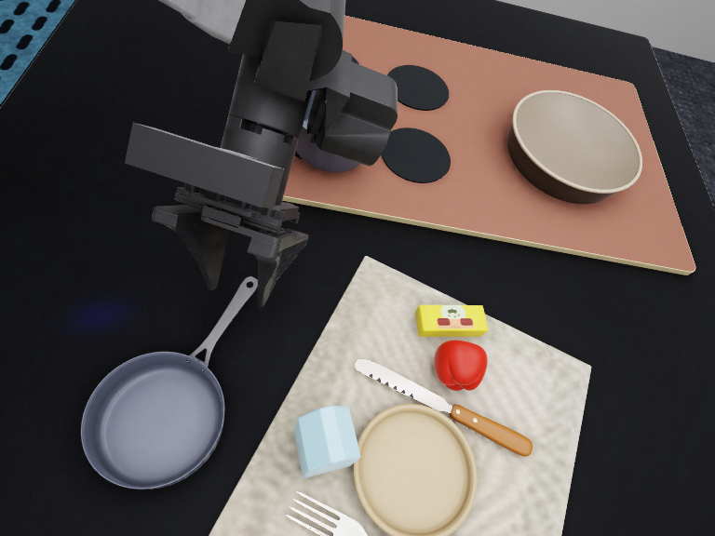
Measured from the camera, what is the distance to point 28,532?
0.384 m

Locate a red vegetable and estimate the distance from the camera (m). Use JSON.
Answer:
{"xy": [468, 372], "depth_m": 0.471}

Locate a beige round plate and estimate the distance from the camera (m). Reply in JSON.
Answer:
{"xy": [415, 458], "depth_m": 0.463}

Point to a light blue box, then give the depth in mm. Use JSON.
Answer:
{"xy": [317, 444], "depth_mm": 394}

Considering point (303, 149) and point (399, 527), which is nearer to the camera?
point (399, 527)

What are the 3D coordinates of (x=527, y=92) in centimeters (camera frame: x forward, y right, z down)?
(79.4, 29.2, -30.1)

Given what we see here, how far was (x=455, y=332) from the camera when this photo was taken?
531 millimetres

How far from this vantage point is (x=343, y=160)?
59.5 cm

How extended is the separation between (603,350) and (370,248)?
0.318 meters

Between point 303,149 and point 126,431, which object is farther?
point 303,149

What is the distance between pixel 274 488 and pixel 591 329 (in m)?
0.427

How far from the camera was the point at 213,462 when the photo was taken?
0.435m

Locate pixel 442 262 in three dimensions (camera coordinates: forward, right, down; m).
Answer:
(0.598, 0.110, -0.007)

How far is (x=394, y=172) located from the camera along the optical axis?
64.3 cm

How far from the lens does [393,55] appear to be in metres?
0.776

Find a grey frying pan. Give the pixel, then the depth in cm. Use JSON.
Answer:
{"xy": [156, 397], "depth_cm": 45.2}

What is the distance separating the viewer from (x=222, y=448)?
44.3 cm

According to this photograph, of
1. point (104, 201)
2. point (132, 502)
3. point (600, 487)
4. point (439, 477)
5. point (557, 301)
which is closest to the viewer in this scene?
point (132, 502)

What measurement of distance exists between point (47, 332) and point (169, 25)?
1.695 feet

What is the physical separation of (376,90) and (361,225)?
266 millimetres

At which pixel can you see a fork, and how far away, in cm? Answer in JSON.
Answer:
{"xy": [347, 529], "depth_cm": 42.3}

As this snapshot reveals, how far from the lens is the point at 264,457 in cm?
44.3

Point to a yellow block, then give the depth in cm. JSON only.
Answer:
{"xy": [470, 326], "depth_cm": 53.2}
